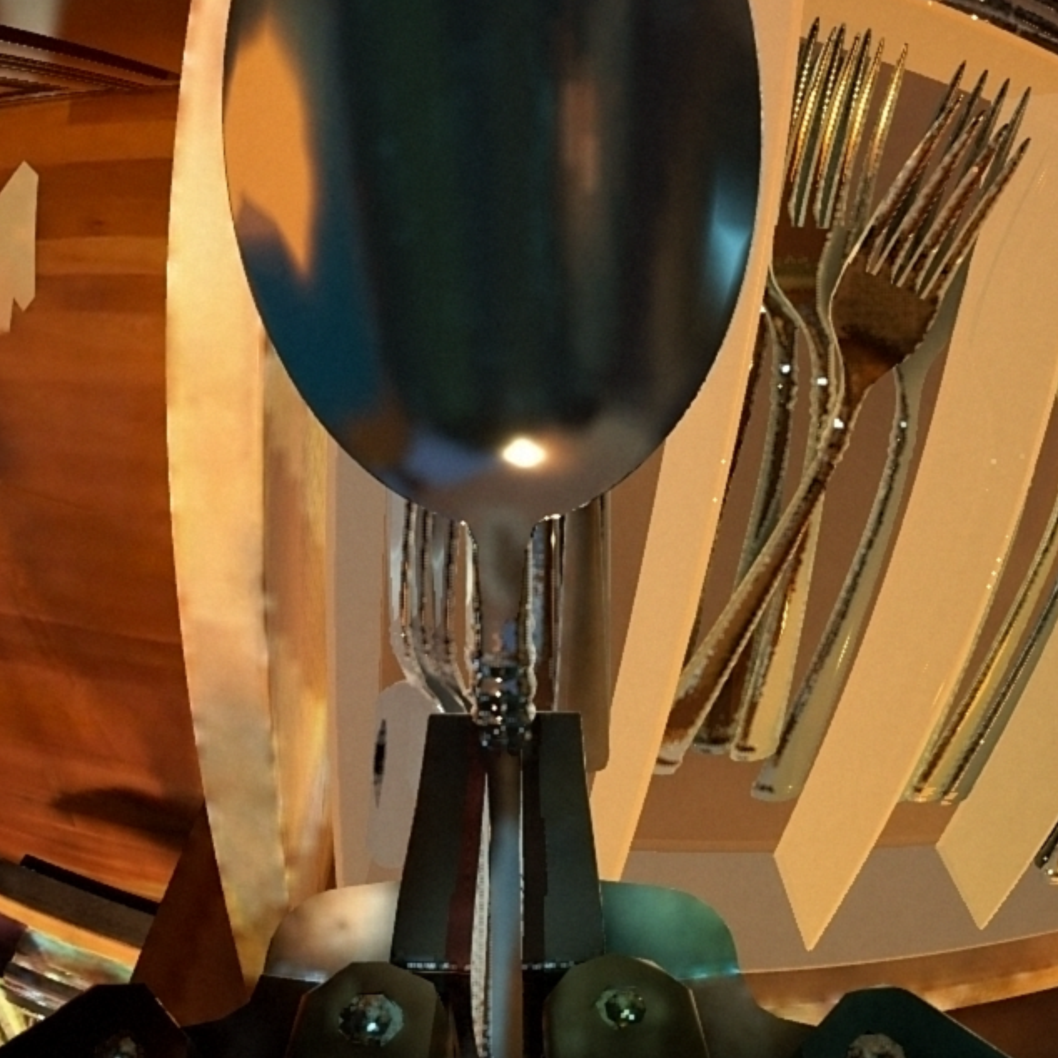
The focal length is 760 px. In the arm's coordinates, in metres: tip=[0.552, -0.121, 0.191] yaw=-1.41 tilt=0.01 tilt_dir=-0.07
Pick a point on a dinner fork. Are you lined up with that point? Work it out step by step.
Dinner fork: pixel (1047, 551)
Going straight down, the gripper lands at: (513, 486)
Error right in the image ~ 0.150 m
Error up in the image ~ -0.012 m
Image right, in the arm's axes = (cos(yaw), sin(yaw)) = (cos(-1.41), sin(-1.41)) = (0.160, -0.987)
Image up, in the arm's axes = (-sin(yaw), cos(yaw)) = (0.987, 0.160)
Move = error right * image right + error up * image up = 0.150 * (0.160, -0.987) + (-0.012) * (0.987, 0.160) = (0.012, -0.150) m
Goal = tip + move = (0.552, -0.121) + (0.012, -0.150) = (0.564, -0.271) m
Length of the move = sqrt(0.012**2 + (-0.150)**2) = 0.150 m
Lined up (within 0.02 m)? 0.150 >= 0.02, so no
